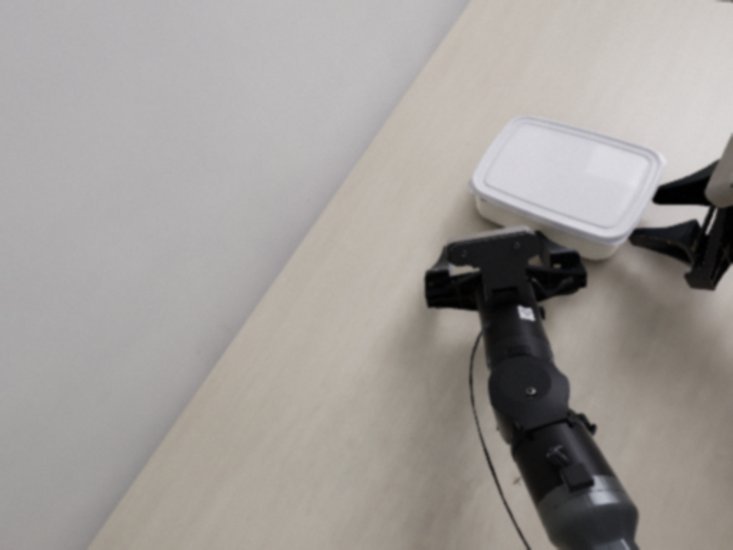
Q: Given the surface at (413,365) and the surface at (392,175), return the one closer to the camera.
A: the surface at (413,365)
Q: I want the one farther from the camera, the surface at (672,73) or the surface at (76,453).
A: the surface at (672,73)
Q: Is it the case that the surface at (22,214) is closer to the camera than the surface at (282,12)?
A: yes
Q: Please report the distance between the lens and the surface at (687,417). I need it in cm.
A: about 41.4 cm
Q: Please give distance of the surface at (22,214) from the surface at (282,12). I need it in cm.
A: about 30.8 cm
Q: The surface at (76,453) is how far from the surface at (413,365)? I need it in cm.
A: about 37.0 cm
